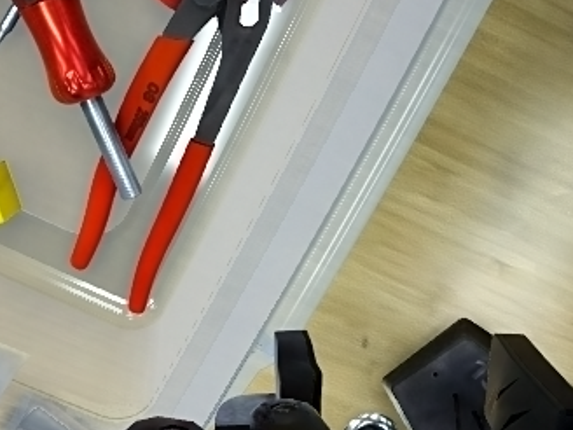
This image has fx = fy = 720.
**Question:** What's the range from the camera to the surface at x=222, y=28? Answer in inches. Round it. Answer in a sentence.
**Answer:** From the lens, the surface at x=222, y=28 is about 13 in away.

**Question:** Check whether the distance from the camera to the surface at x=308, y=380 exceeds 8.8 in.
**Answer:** No

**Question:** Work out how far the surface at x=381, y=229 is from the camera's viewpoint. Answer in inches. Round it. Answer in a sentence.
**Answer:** The z-distance from the camera to the surface at x=381, y=229 is 14 in.

